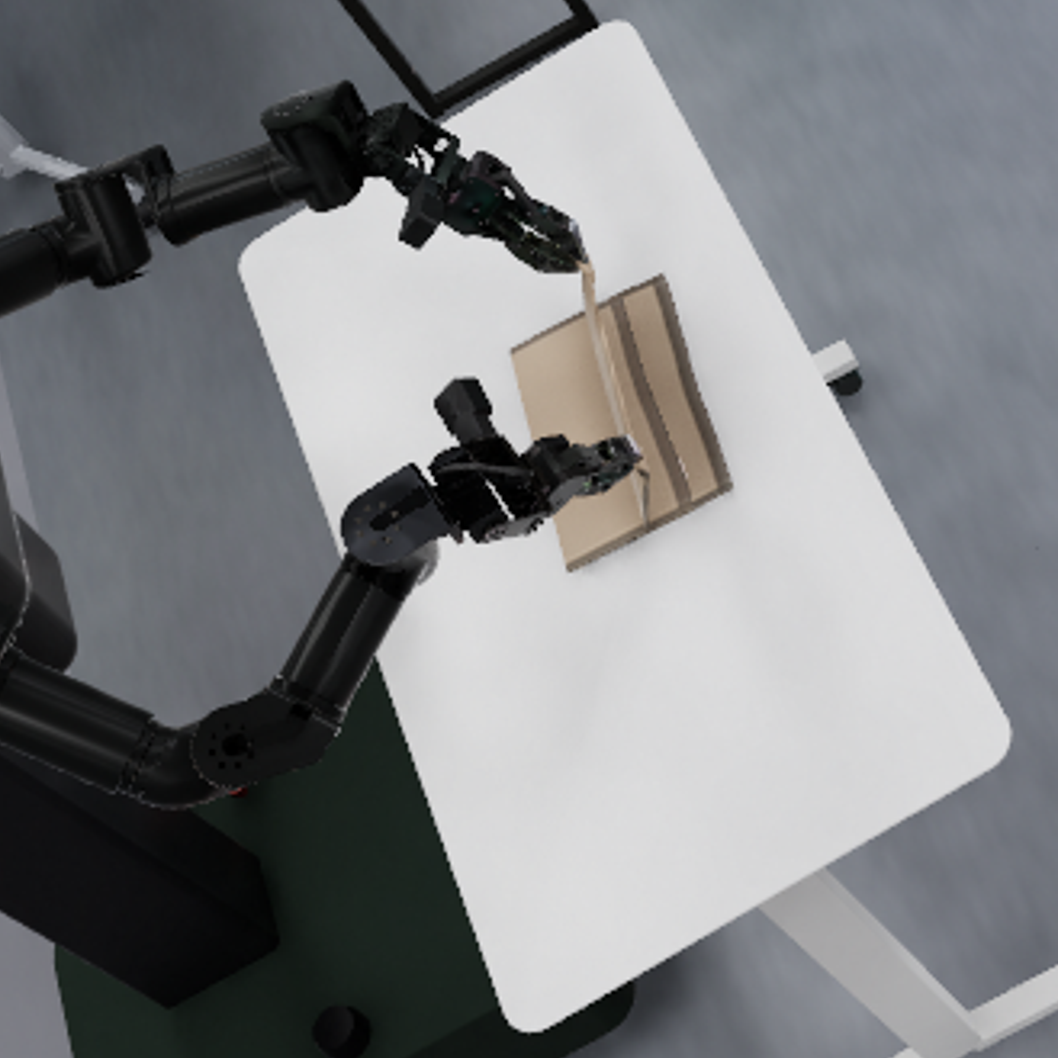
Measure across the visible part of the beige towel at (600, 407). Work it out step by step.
Actual span ≈ 20.4 cm
Opposite edges: (530, 430), (693, 378)
Span in pixels = √((693 - 530)² + (430 - 378)²) = 171 px
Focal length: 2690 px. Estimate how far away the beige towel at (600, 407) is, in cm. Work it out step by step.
Depth = focal length · actual span / span in pixels = 2690 · 20.4 / 171 = 320.9 cm
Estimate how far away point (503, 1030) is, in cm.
331.8
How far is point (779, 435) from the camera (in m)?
2.975
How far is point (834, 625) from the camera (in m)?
2.820
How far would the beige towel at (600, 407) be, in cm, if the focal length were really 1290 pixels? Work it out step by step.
Depth = focal length · actual span / span in pixels = 1290 · 20.4 / 171 = 153.9 cm
